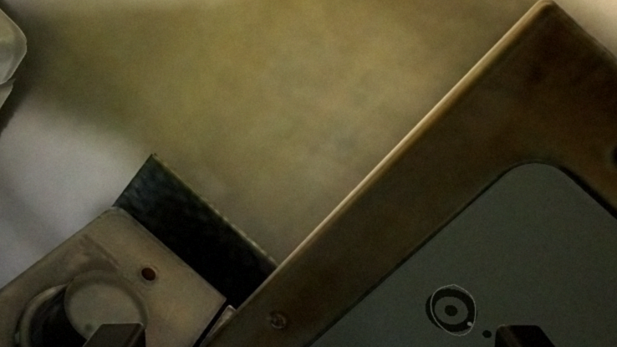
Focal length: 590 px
Prompt: Which is farther from the spot the photo was taken from, point (x=243, y=316) or point (x=28, y=233)?
Response: point (x=28, y=233)

Prompt: Check: point (x=546, y=127) nearer than 7 cm to camera? True or false?
Response: false

Prompt: Depth to point (x=266, y=200), please. [centimetres] Number only.
Response: 28.0

Prompt: how far away is point (x=236, y=211) from the camera in this shot
[centimetres] Number only.
Response: 28.7

Prompt: So how far is point (x=546, y=127) from point (x=97, y=51)? [centimetres] Number only.
Response: 20.3

Prompt: From this vantage point, how far off is point (x=97, y=51)? [centimetres] Number only.
Response: 27.5

